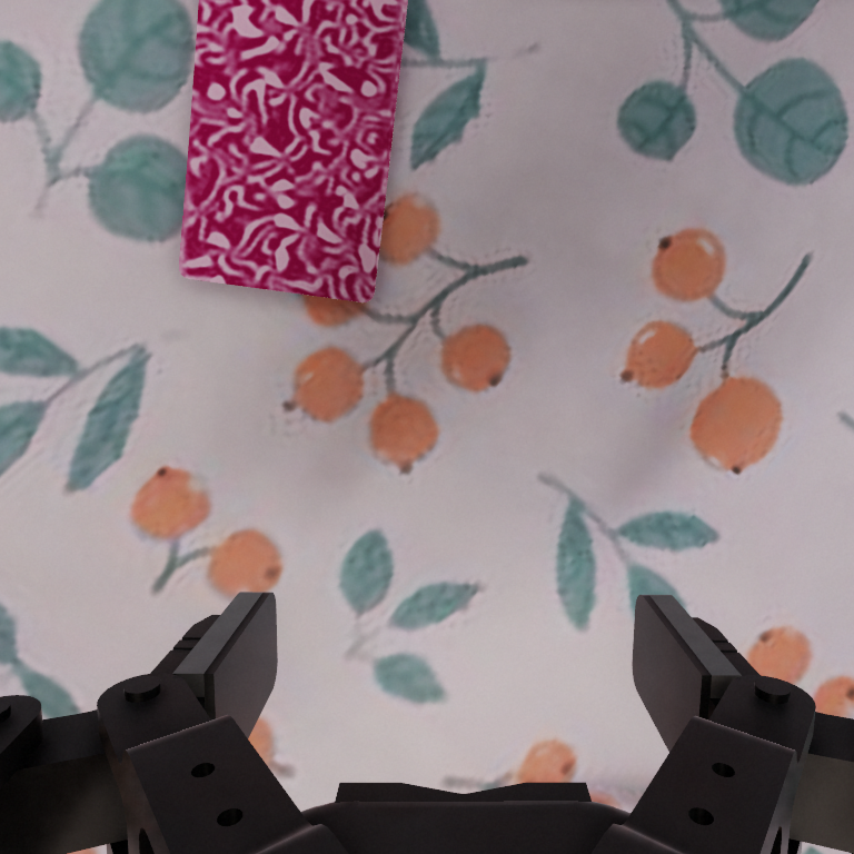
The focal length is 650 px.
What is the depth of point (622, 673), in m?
0.212
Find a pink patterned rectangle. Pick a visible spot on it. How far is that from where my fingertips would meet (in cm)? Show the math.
Where the fingertips would meet: at (456, 627), depth: about 14.7 cm
Pink patterned rectangle: at (259, 182), depth: about 18.6 cm
Forward = object depth - fingertip depth = 18.6 - 14.7 = 3.9 cm
Right of the fingertips: about -5.7 cm
Down from the fingertips: about -11.5 cm
Total distance = sqrt(forward^2 + right^2 + down^2) = sqrt(3.9^2 + (-5.7)^2 + (-11.5)^2) = 13.4 cm
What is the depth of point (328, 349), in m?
0.195
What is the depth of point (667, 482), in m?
0.204
